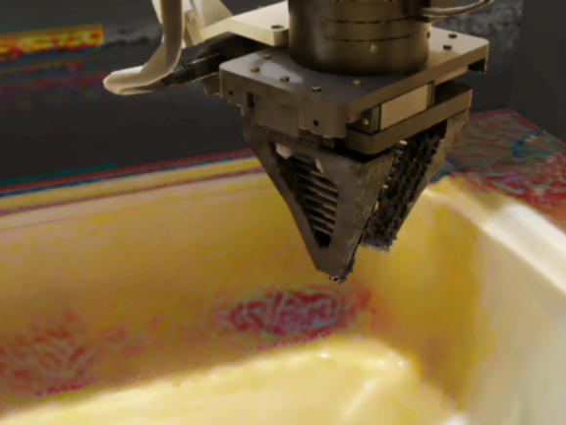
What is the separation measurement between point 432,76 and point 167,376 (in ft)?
1.47

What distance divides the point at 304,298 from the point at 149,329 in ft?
0.45

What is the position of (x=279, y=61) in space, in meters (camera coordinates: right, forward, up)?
(-0.001, 0.342, 0.061)

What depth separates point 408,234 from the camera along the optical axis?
694mm

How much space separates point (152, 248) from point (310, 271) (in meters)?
0.14

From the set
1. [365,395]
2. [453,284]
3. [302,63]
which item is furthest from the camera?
[365,395]

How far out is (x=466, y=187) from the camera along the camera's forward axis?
658 millimetres

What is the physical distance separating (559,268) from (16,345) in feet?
1.35

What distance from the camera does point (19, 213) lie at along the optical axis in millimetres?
627

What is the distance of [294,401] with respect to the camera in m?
0.71

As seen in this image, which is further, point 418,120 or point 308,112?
point 418,120

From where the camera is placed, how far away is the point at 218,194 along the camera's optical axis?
68.2 centimetres

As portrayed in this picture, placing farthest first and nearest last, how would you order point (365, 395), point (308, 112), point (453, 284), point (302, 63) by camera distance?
point (365, 395) > point (453, 284) > point (302, 63) > point (308, 112)

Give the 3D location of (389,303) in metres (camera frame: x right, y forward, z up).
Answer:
(0.092, 0.734, -0.078)

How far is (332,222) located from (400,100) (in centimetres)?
6.7

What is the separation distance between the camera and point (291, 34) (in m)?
0.34

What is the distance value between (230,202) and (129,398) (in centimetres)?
18.3

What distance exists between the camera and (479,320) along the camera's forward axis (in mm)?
632

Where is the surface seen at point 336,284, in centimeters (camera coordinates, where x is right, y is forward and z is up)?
(4.7, 74.1, -6.3)

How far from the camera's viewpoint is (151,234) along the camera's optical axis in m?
0.67

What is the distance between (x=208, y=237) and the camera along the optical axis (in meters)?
0.69

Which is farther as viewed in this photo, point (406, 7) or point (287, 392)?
point (287, 392)

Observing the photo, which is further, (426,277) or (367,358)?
(367,358)
